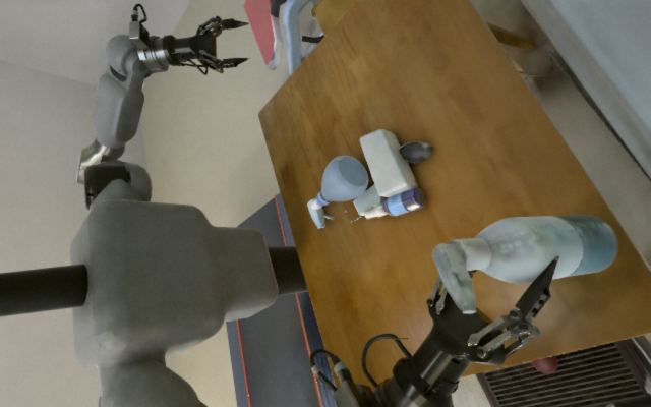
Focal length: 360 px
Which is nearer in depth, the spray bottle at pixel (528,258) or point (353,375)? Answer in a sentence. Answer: Pretty sure it's the spray bottle at pixel (528,258).
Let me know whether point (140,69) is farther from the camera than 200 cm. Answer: Nope
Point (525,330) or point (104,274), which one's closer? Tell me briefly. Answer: Looks like point (525,330).
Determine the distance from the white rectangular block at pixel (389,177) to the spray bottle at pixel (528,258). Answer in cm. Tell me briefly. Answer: ~35.7 cm
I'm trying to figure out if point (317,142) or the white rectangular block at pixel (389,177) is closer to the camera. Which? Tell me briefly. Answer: Closer: the white rectangular block at pixel (389,177)
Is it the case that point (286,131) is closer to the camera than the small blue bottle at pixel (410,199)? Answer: Nope
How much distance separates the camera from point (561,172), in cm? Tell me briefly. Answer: Roughly 51.8 cm from the viewpoint.
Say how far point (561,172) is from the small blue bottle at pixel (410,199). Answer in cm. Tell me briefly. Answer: Roughly 22.9 cm.
